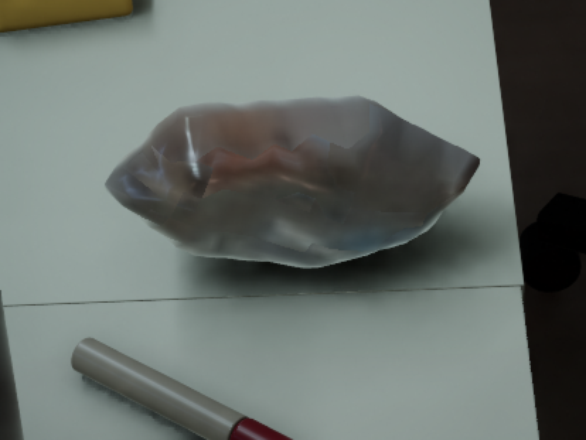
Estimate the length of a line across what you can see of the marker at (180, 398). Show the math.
True size: about 1.5 cm
Endpoints: (170, 419), (187, 386)
Size in the image = sqrt((187 - 170)^2 + (419 - 386)^2) = 37 px
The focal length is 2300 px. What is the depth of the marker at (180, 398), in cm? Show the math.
Distance from the camera = focal length * true size / size in the image = 2300 * 1.5 / 37 = 93.2 cm
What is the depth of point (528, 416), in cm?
91.8
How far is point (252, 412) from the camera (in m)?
0.926
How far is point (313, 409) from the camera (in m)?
0.926
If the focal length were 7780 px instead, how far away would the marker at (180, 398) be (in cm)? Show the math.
Distance from the camera = focal length * true size / size in the image = 7780 * 1.5 / 37 = 315.4 cm
